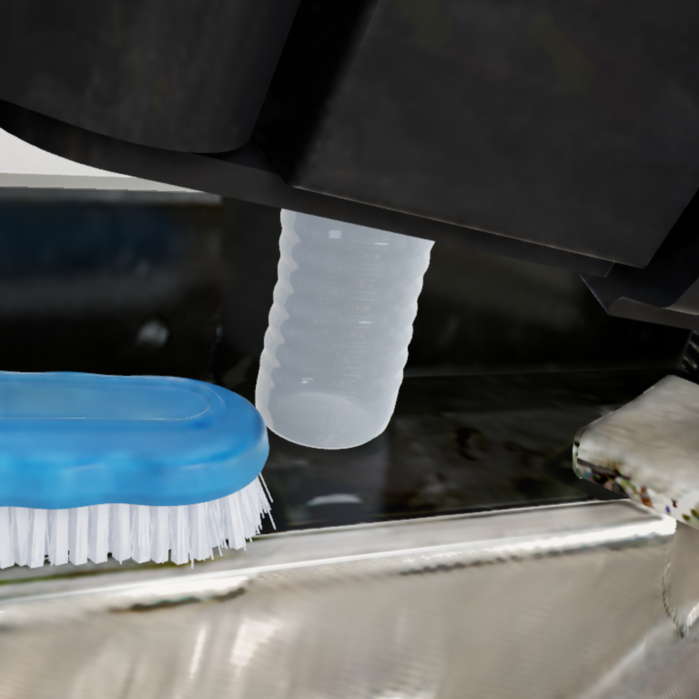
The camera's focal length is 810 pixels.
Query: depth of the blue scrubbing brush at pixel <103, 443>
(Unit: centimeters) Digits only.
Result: 24.2
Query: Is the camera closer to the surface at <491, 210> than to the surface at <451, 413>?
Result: yes
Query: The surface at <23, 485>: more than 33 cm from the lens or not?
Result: no
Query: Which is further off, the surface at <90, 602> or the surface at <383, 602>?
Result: surface at <383, 602>
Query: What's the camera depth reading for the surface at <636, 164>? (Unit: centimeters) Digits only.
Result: 17.3
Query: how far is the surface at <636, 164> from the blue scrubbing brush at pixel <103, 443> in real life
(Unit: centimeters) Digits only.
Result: 16.6
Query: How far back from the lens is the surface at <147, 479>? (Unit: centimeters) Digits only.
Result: 24.0
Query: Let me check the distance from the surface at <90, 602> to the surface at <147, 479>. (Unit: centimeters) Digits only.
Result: 4.4
